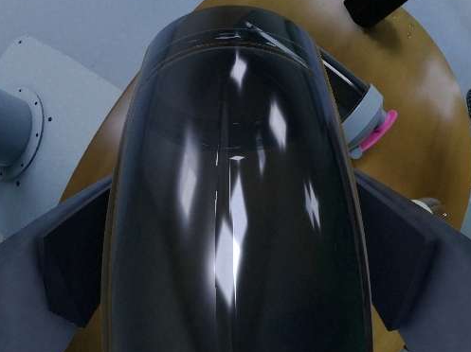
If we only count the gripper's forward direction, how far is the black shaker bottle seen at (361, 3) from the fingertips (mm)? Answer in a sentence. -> Along the tool axis, the black shaker bottle seen at (361, 3) sits beyond the tool tip by 274 mm.
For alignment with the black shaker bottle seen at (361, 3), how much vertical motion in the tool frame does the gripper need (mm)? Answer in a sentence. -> To line the gripper up with the black shaker bottle seen at (361, 3) in its own frame, it must move 214 mm up.
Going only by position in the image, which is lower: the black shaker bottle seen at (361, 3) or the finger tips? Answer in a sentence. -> In the image, the finger tips appear lower than the black shaker bottle seen at (361, 3).
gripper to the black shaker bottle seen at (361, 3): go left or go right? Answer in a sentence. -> For alignment with the black shaker bottle seen at (361, 3), the direction of travel is right.
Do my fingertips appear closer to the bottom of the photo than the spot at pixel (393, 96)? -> Yes.
